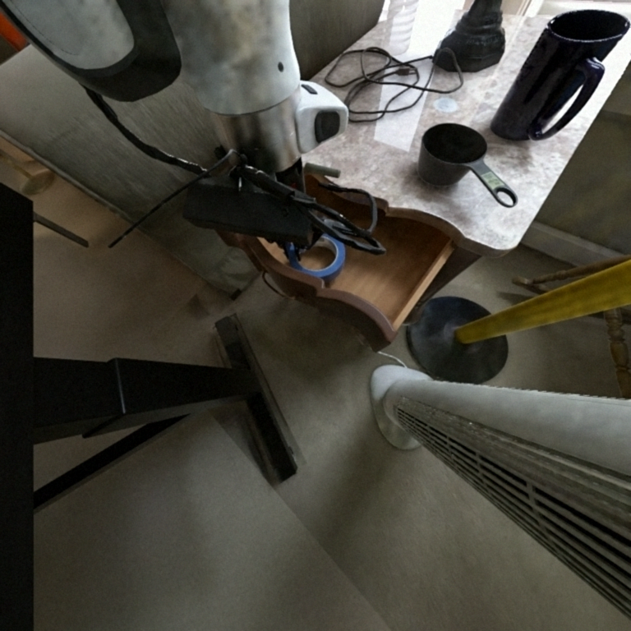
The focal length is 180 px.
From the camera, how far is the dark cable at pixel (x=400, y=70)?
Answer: Roughly 383 mm.
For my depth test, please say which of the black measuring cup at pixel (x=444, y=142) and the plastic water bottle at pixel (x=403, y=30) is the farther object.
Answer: That would be the plastic water bottle.
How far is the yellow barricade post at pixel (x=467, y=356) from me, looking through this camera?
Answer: Approximately 658 mm.
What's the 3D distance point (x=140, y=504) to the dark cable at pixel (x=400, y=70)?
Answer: Roughly 1473 mm.
